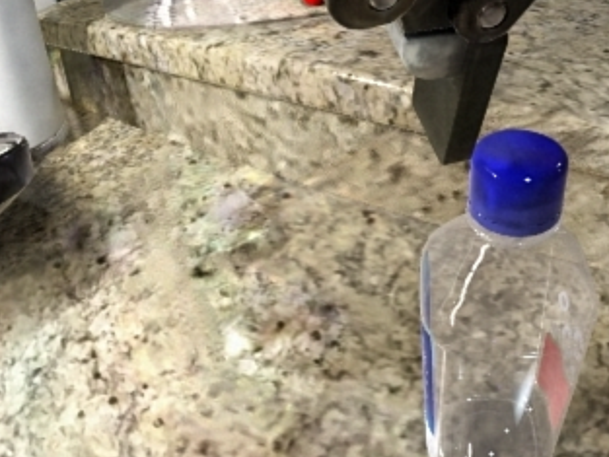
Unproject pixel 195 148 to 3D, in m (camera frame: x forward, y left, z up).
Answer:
(0.546, 0.111, 0.076)

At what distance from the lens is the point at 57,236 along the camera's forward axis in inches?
18.25

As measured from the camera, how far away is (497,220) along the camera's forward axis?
0.515 feet

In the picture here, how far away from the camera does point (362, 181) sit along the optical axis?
0.429m

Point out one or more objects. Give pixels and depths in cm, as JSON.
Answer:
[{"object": "water bottle", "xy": [504, 395], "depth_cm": 18.6}, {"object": "paper towel roll", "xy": [0, 32], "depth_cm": 48.3}]

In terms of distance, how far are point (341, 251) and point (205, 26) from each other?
245 mm

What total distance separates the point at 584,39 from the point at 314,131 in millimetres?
232

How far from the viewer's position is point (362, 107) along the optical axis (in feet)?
1.236

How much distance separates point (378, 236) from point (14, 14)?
42.6 centimetres

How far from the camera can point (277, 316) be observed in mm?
364

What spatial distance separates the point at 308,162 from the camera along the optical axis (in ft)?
1.490

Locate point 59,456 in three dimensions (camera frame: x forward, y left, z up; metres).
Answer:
(0.298, 0.155, -0.137)

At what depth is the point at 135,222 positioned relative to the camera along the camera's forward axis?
0.464 m

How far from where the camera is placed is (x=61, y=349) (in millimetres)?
364
